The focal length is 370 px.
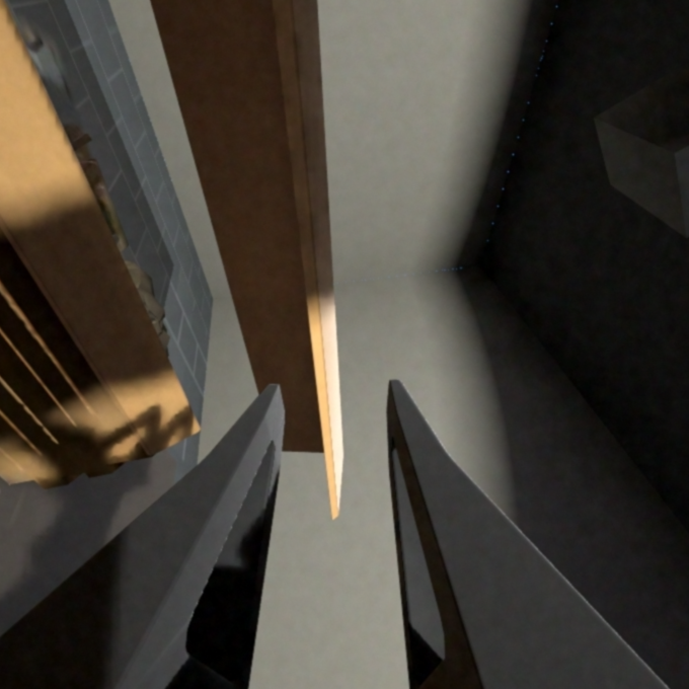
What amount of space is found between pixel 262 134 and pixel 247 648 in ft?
0.469

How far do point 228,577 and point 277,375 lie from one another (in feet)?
0.400

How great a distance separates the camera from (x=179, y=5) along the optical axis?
4.03 inches

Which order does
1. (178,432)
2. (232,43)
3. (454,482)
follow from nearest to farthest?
(454,482) → (232,43) → (178,432)

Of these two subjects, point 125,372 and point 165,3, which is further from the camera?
point 125,372

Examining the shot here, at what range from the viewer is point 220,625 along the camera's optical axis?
0.082m

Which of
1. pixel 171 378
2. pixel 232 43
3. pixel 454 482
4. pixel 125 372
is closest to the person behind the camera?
pixel 454 482

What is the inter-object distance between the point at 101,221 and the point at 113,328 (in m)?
0.073

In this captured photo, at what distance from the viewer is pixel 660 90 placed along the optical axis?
9.8 cm

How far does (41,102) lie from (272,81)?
148mm

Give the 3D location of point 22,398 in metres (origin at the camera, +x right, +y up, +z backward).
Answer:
(-0.231, -0.039, -0.271)

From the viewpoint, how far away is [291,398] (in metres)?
0.214

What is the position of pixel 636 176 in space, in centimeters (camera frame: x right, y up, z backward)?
(8.3, 4.8, -10.1)

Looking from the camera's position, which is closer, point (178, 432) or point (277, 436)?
point (277, 436)

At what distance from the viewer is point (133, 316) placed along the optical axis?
26.0 cm

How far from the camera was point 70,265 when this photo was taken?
22.3 centimetres

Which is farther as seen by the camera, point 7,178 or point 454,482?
point 7,178

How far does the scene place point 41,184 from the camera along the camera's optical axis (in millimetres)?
197

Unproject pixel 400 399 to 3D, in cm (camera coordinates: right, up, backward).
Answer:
(1.4, -1.3, -8.8)

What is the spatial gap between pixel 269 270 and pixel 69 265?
147 millimetres

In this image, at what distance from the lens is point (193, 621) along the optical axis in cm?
8.2

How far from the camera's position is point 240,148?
126 millimetres
